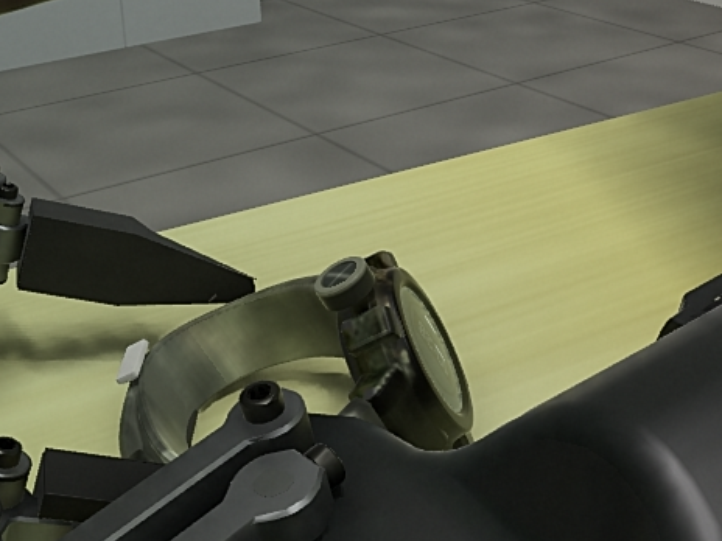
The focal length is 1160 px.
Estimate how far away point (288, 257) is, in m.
0.36
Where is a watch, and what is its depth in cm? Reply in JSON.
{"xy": [396, 387], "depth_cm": 23.5}
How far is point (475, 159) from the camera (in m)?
0.43
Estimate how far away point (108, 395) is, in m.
0.29
